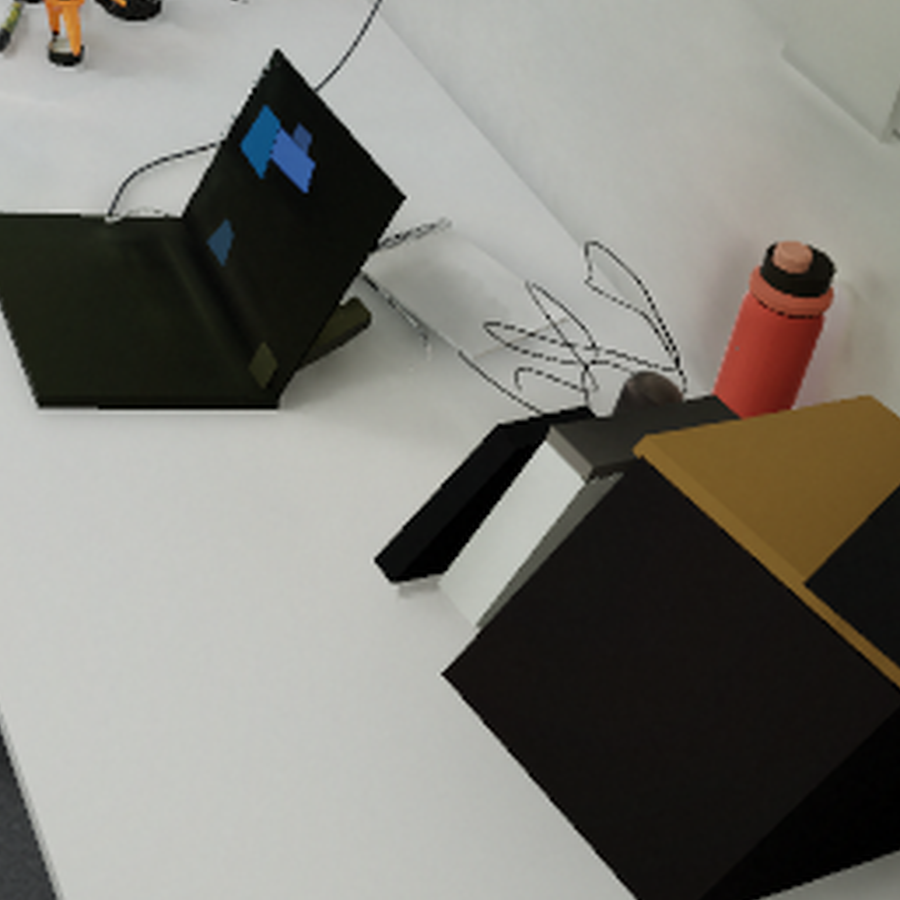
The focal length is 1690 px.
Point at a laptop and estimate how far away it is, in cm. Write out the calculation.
Pixel: (85, 341)
Opposite edges: (21, 364), (384, 172)
Size in pixels = √((384 - 21)² + (364 - 172)²) = 411 px
Actual size ≈ 41.4 cm
Distance = focal length · actual size / size in pixels = 1690 · 41.4 / 411 = 170.2 cm
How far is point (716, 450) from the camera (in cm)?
140.4
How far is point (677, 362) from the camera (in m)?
1.852
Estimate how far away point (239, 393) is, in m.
1.710
